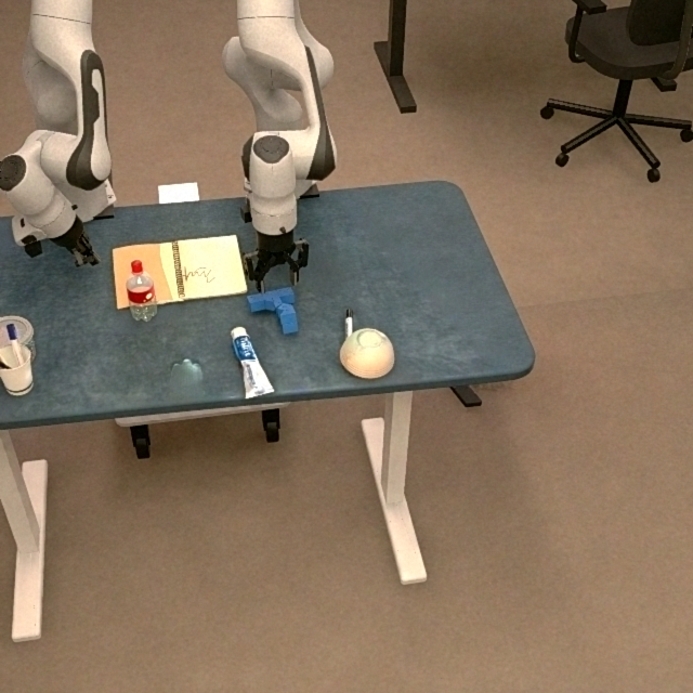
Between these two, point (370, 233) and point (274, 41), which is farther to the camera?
point (370, 233)

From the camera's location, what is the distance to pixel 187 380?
2063 millimetres

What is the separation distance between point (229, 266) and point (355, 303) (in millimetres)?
309

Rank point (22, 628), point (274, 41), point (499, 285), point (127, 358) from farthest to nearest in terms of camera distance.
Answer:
point (22, 628) → point (499, 285) → point (127, 358) → point (274, 41)

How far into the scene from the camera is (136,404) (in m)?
2.014

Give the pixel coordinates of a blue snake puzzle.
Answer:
(277,303)

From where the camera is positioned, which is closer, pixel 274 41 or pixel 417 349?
pixel 274 41

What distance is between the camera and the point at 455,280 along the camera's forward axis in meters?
2.301

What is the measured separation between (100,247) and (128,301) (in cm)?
22.0

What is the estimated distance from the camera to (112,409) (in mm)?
2005

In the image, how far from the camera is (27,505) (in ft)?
8.699

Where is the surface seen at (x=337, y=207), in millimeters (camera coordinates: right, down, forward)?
(-22, -340, 2497)

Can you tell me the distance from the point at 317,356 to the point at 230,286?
0.292m

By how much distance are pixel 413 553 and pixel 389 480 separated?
0.207 meters

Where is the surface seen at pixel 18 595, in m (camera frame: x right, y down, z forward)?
(-0.846, 0.642, 2.639)

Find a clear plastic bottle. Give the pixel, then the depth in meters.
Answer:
(139, 308), 2.148 meters

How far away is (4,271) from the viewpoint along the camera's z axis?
230.3 cm

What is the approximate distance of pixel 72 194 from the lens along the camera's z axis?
2388mm

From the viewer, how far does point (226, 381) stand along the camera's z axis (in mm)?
2062
